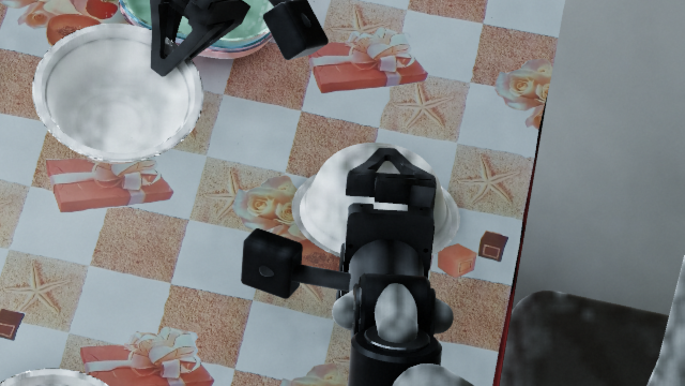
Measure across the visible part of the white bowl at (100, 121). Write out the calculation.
Actual size ~ 13.5 cm
Opposite edges: (50, 48), (182, 139)
Apparent size = sqrt((182 - 50)**2 + (139 - 48)**2) = 160 px
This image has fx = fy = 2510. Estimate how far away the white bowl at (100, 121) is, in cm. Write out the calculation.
Distance = focal length * actual size / apparent size = 2510 * 13.5 / 160 = 211.8 cm
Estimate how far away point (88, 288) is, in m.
2.01
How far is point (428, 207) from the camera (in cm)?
189.3
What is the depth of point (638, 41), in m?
2.88
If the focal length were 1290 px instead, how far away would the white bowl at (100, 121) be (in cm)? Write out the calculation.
Distance = focal length * actual size / apparent size = 1290 * 13.5 / 160 = 108.8 cm
